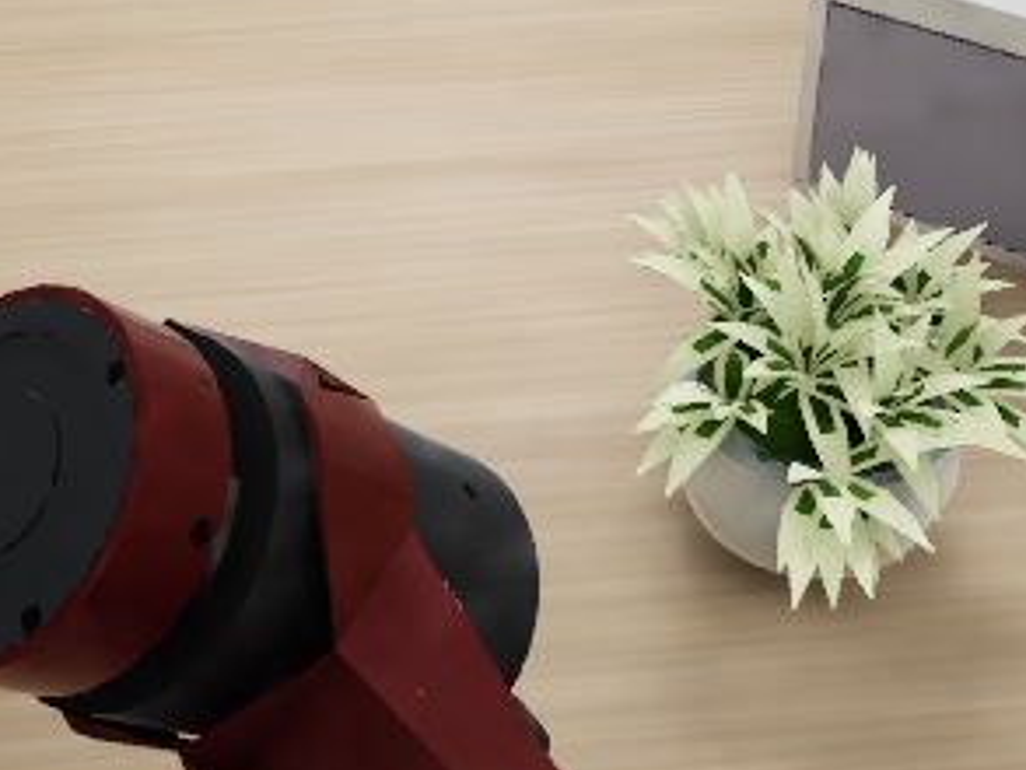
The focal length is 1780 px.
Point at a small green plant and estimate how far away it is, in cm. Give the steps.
Location: (824, 446)
Opposite edges: (725, 194), (921, 545)
Span in the image = sqrt((921 - 725)**2 + (545 - 194)**2) = 402 px
Actual span ~ 9.1 cm
Depth = focal length * actual span / span in the image = 1780 * 9.1 / 402 = 40.3 cm
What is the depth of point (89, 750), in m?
0.386
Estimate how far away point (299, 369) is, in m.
0.280
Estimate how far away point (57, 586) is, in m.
0.239
